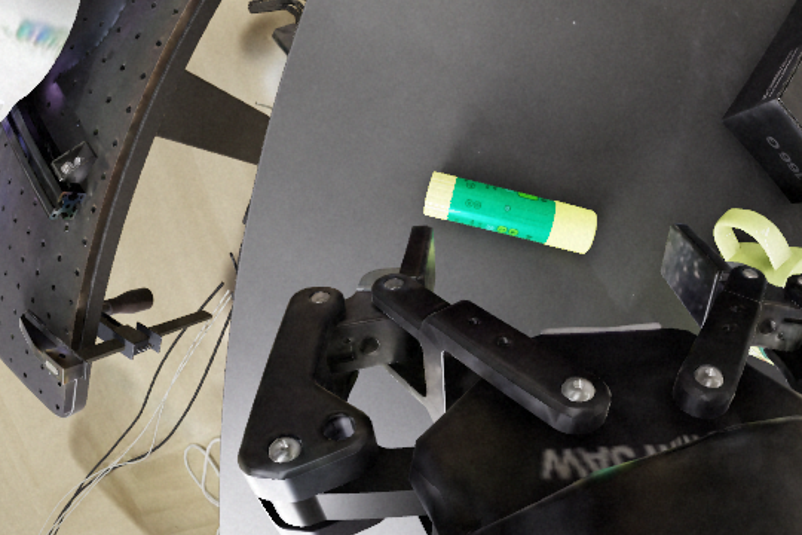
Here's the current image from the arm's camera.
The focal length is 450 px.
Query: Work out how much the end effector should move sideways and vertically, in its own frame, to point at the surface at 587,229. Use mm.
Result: Right: 49 mm; down: 47 mm.
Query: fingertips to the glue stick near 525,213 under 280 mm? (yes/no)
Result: Yes.
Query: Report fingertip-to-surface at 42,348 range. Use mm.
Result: 431 mm.
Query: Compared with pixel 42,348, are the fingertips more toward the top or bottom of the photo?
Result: Top.
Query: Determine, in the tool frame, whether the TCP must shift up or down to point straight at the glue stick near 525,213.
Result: Down.
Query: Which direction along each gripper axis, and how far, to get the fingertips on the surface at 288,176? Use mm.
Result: Left: 164 mm; down: 24 mm; forward: 155 mm.
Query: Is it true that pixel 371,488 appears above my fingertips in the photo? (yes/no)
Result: No.
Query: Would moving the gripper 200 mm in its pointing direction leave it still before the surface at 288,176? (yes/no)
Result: No.
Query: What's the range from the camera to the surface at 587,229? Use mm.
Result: 290 mm.
